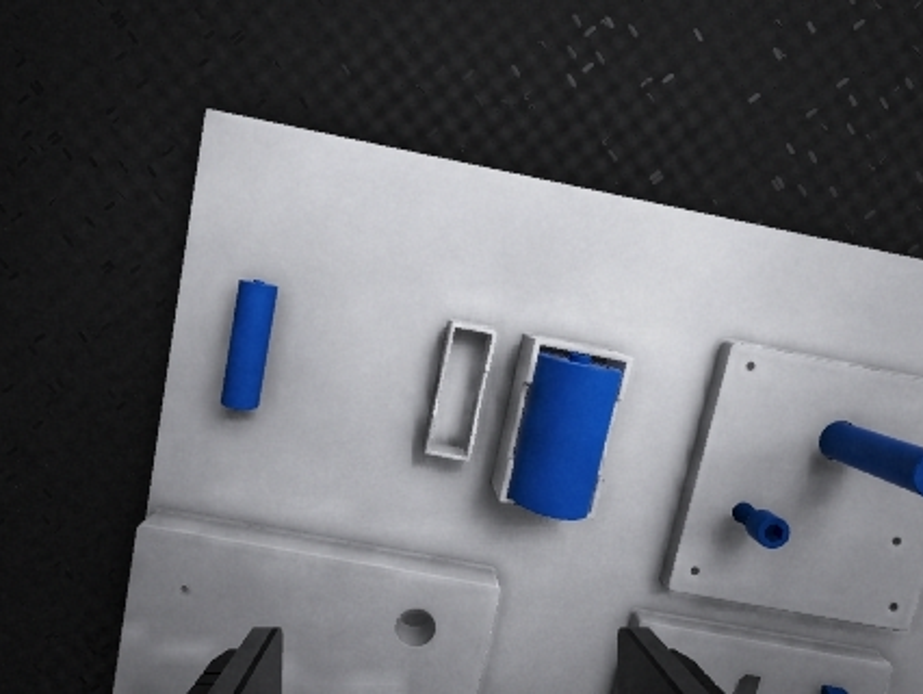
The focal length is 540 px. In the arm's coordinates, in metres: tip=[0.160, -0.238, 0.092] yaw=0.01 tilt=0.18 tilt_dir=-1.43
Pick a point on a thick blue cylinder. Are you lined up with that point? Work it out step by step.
Thick blue cylinder: at (564, 400)
Where the gripper would land: (433, 510)
Error right in the image ≈ 0.047 m
Error up in the image ≈ 0.056 m
Image right, in the arm's axes = (cos(yaw), sin(yaw)) = (cos(0.01), sin(0.01)) = (1.000, 0.010)
Image up, in the arm's axes = (-sin(yaw), cos(yaw)) = (-0.010, 1.000)
Move = error right × image right + error up × image up = 0.047 × (1.000, 0.010) + 0.056 × (-0.010, 1.000) = (0.046, 0.056) m
Target = tip + move = (0.160, -0.238) + (0.046, 0.056) = (0.206, -0.182) m
Length of the move = √(0.046² + 0.056²) = 0.072 m
Lined up (within 0.02 m)? 0.072 ≥ 0.02, so no
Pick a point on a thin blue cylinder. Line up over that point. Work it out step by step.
Thin blue cylinder: at (248, 387)
Where the gripper would land: (433, 510)
Error right in the image ≈ -0.073 m
Error up in the image ≈ 0.058 m
Image right, in the arm's axes = (cos(yaw), sin(yaw)) = (cos(0.01), sin(0.01)) = (1.000, 0.010)
Image up, in the arm's axes = (-sin(yaw), cos(yaw)) = (-0.010, 1.000)
Move = error right × image right + error up × image up = -0.073 × (1.000, 0.010) + 0.058 × (-0.010, 1.000) = (-0.074, 0.057) m
Target = tip + move = (0.160, -0.238) + (-0.074, 0.057) = (0.086, -0.181) m
Length of the move = √((-0.074)² + 0.057²) = 0.093 m
Already lined up (within 0.02 m)? 0.093 ≥ 0.02, so no
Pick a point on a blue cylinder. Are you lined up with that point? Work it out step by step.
Blue cylinder: at (852, 452)
Where the gripper would land: (433, 510)
Error right in the image ≈ 0.162 m
Error up in the image ≈ 0.033 m
Image right, in the arm's axes = (cos(yaw), sin(yaw)) = (cos(0.01), sin(0.01)) = (1.000, 0.010)
Image up, in the arm's axes = (-sin(yaw), cos(yaw)) = (-0.010, 1.000)
Move = error right × image right + error up × image up = 0.162 × (1.000, 0.010) + 0.033 × (-0.010, 1.000) = (0.162, 0.035) m
Target = tip + move = (0.160, -0.238) + (0.162, 0.035) = (0.322, -0.203) m
Length of the move = √(0.162² + 0.035²) = 0.166 m
Lined up (within 0.02 m)? 0.166 ≥ 0.02, so no
